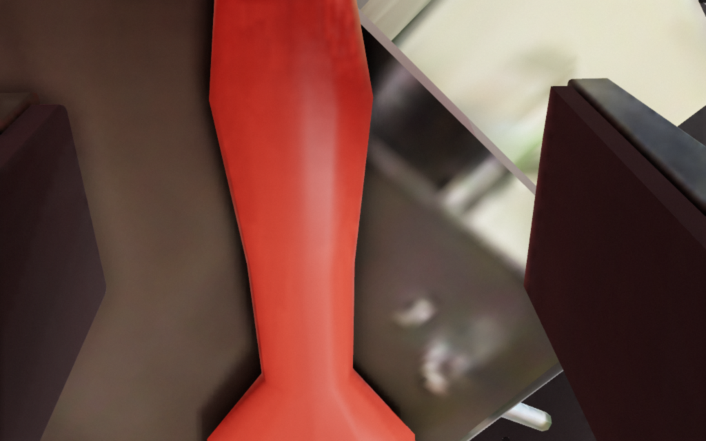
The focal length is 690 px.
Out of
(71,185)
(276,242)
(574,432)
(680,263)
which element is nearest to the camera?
(680,263)

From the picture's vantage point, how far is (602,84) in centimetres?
6.8

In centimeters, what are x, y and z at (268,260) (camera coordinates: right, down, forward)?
(-1.1, 0.5, 9.1)

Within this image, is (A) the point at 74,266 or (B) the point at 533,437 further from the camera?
(B) the point at 533,437

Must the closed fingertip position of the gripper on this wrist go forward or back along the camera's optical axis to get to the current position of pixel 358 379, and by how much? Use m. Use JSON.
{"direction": "forward", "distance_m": 0.032}

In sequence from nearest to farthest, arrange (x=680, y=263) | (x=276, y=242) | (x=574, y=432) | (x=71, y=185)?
(x=680, y=263) → (x=71, y=185) → (x=276, y=242) → (x=574, y=432)

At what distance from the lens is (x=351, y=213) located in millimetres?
89

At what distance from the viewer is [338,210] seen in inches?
3.45

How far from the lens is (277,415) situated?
10.4 centimetres

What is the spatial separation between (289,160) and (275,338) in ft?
0.09

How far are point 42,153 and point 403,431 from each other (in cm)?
7.3

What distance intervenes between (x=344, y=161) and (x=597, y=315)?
3.7 centimetres

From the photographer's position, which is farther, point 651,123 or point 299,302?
point 299,302

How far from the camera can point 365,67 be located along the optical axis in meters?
0.08

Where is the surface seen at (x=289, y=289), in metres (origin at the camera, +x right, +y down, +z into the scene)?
(-0.009, 0.009, 0.093)

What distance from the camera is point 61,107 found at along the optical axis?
2.62 inches

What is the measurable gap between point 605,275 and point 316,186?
0.04 metres

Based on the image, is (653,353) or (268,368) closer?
(653,353)

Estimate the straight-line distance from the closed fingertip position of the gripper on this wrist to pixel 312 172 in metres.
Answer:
0.01

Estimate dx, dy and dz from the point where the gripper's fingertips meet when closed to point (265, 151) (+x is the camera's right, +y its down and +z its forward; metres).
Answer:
(-0.006, -0.006, 0.008)

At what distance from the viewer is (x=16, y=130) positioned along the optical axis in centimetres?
6.1

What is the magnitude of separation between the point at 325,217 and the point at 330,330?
0.73 inches

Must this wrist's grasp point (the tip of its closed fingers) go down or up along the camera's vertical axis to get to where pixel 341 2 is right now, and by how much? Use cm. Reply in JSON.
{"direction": "up", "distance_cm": 2.1}

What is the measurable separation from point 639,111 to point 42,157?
5.4cm

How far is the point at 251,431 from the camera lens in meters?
0.11

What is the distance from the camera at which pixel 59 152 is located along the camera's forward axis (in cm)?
6.5

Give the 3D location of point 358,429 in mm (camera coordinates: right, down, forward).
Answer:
(1, 33, 107)
